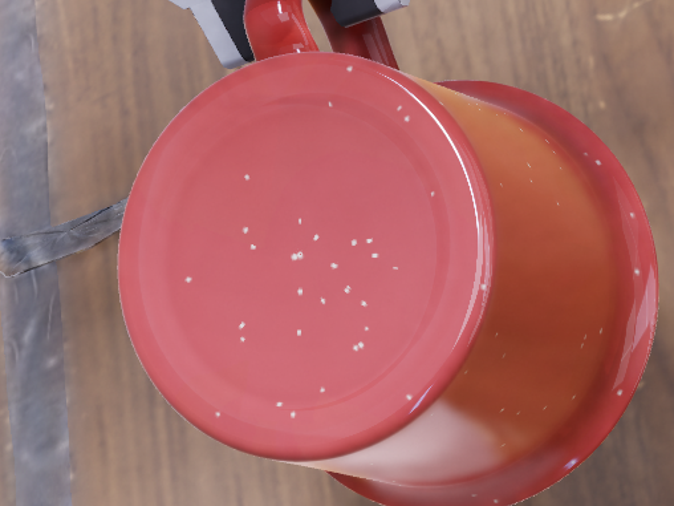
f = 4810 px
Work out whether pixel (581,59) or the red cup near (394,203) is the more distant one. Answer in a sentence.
Between pixel (581,59) and the red cup near (394,203), the greater distance from the camera belongs to pixel (581,59).
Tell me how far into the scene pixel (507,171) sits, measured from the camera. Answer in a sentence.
The range from the camera to pixel (507,171) is 954 mm.
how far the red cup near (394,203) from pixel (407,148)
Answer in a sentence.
The direct distance between the red cup near (394,203) and pixel (407,148) works out to 11 mm.
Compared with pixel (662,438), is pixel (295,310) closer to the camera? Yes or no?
yes
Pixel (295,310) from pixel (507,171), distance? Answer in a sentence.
Taking depth into account, pixel (295,310) and pixel (507,171) are 50 mm apart.
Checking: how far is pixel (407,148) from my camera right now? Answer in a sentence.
Measured from the camera, pixel (407,148) is 943 mm away.
